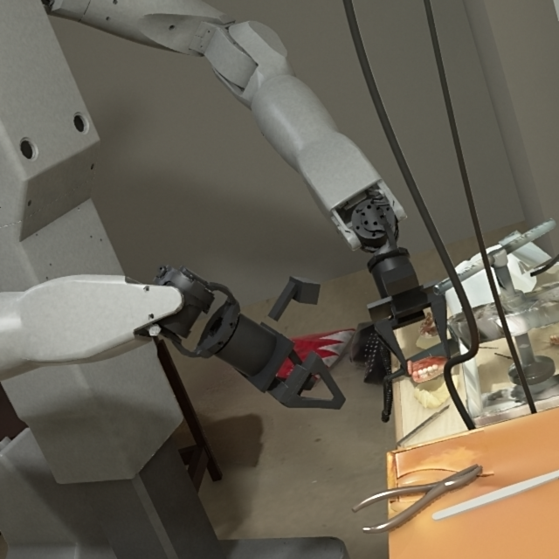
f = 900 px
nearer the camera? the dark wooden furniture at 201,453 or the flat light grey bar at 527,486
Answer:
flat light grey bar
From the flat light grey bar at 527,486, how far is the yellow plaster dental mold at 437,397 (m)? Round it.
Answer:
0.4
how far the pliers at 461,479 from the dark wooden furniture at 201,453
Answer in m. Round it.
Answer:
1.8
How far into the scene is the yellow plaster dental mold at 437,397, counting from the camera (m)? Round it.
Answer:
1.2
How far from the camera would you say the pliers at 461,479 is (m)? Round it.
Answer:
0.8
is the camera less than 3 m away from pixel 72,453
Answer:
Yes
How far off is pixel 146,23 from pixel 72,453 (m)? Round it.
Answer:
0.7
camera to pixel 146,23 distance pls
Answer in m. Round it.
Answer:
1.5
